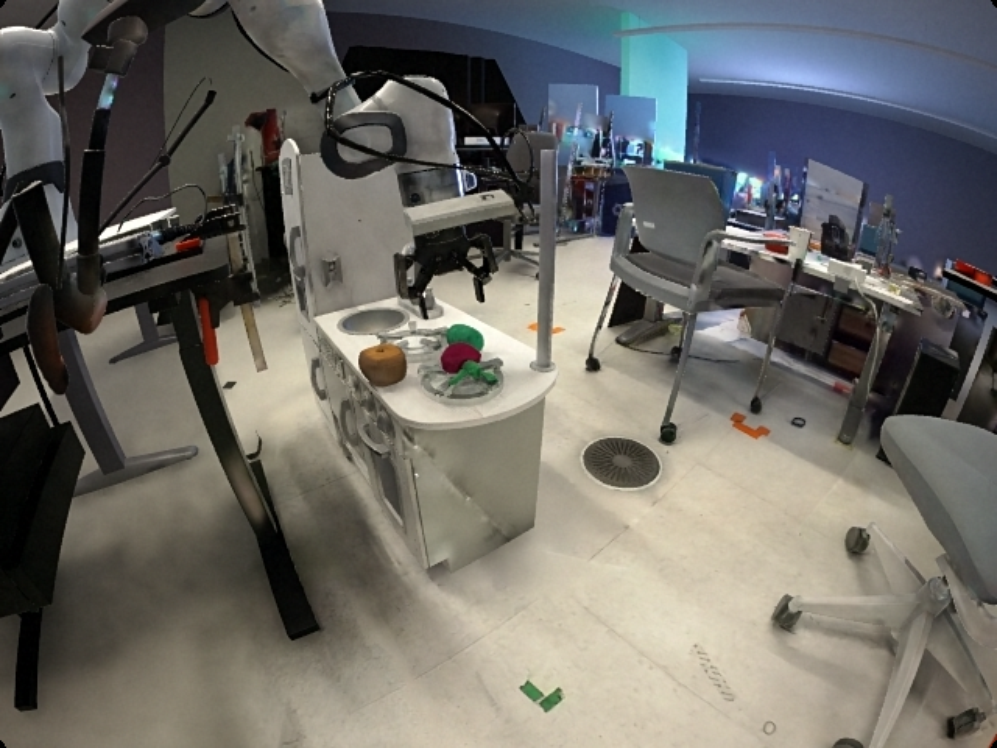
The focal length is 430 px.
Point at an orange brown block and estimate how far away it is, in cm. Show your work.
Location: (379, 366)
Opposite edges: (361, 372), (406, 357)
Span in the image = √((406 − 361)² + (372 − 357)²) = 47 px
Real span ≈ 7.6 cm
Depth = focal length × real span ÷ span in the image = 430 × 7.6 ÷ 47 = 69.5 cm
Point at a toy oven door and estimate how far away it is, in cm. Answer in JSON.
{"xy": [391, 469], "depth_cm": 76.3}
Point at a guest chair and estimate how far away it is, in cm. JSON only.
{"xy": [697, 270], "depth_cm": 105.4}
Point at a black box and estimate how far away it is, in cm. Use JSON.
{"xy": [919, 385], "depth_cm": 92.0}
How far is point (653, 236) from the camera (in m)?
1.230
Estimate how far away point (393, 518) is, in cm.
86.0
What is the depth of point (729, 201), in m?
1.490
